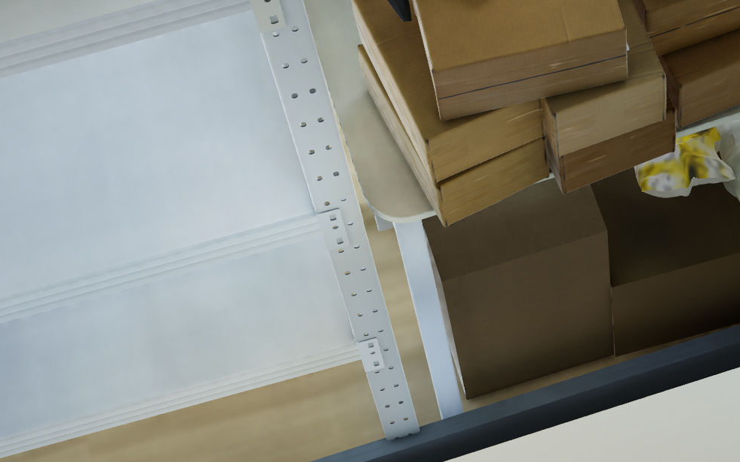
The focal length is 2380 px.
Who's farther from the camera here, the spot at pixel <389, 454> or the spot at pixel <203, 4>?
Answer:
Farther: the spot at pixel <389, 454>
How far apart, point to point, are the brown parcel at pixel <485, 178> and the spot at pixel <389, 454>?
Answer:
The distance is about 0.74 m.
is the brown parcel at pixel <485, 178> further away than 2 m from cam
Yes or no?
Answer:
Yes.
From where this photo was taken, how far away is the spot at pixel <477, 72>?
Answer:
I'd estimate 2.32 m.
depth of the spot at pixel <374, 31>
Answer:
About 2.45 m from the camera.
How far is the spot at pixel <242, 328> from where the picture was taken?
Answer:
Its depth is about 2.87 m.
